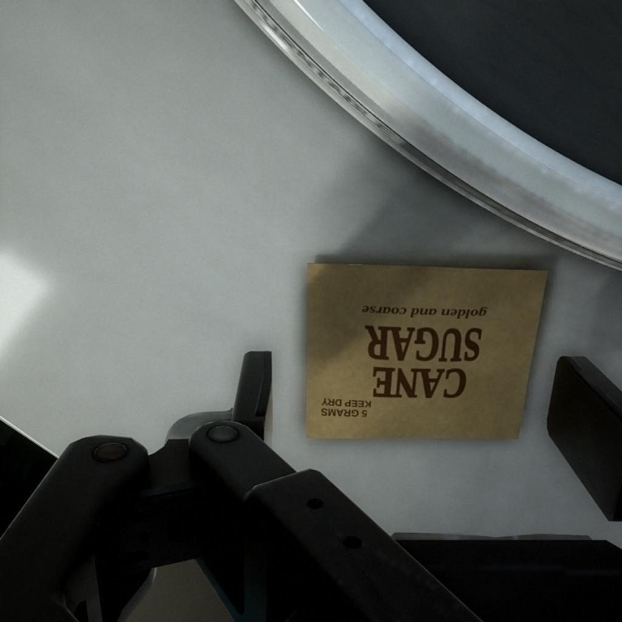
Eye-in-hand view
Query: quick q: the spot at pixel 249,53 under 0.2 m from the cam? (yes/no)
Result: yes
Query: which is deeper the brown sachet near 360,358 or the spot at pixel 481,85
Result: brown sachet near 360,358
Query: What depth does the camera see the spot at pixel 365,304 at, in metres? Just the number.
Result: 0.169
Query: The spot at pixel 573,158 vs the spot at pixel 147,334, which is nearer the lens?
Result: spot at pixel 573,158
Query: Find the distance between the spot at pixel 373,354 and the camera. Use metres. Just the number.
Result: 0.172
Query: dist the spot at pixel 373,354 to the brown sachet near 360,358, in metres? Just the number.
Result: 0.004
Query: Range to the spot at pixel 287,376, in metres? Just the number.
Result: 0.181
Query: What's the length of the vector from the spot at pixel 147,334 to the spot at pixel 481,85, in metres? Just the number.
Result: 0.104
